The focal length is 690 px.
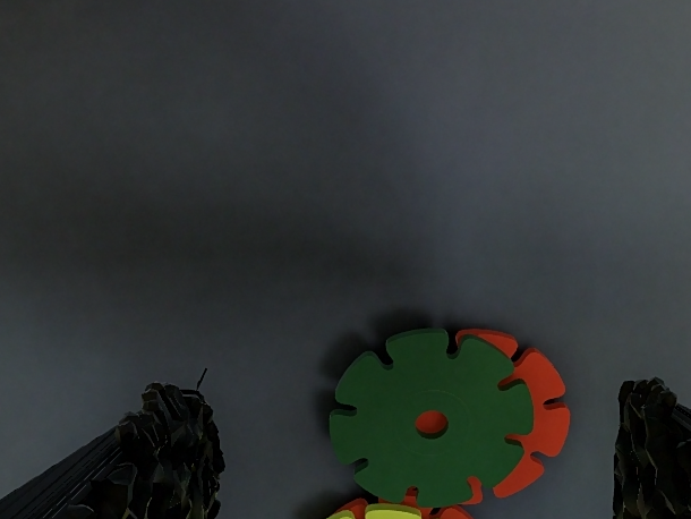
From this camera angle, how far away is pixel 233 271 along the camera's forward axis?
0.109 m

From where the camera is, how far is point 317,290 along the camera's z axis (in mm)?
109

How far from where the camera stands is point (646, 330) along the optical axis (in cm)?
11.1

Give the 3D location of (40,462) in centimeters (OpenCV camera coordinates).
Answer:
(-5.3, 3.5, 12.1)

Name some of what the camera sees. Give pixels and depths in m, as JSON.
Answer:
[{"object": "dark green snowflake block", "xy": [391, 392], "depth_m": 0.110}]

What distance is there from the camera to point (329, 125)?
0.101 meters

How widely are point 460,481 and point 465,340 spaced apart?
0.087ft

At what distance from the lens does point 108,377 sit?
0.379 feet

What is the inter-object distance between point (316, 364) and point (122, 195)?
4.0cm

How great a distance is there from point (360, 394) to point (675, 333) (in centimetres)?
5.3

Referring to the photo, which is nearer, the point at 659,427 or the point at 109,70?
the point at 659,427

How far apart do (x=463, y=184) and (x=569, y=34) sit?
0.025m

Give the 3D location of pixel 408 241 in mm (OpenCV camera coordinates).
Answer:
(10, -3, 106)

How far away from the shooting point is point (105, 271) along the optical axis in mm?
109

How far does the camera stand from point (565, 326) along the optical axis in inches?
4.36

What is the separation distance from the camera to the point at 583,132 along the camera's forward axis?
100mm

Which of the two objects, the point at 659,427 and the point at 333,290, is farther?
the point at 333,290

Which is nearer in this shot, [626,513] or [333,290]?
[626,513]
